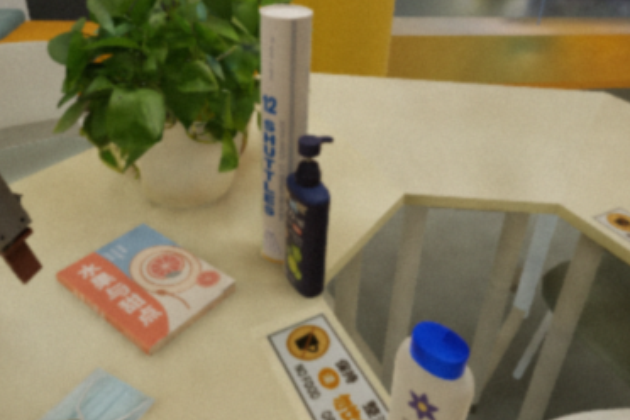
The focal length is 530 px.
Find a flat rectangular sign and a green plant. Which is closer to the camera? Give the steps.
Flat rectangular sign: at (300, 348), depth ~ 68.6 cm
Green plant: at (192, 95), depth ~ 78.3 cm
Depths: 68.6 < 78.3
Closer: flat rectangular sign
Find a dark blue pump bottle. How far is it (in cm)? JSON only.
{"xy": [305, 215], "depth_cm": 69.9}
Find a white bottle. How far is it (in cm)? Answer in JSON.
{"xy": [417, 414], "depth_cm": 47.1}
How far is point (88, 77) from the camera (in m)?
0.770
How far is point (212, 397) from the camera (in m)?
0.617
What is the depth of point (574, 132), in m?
1.309
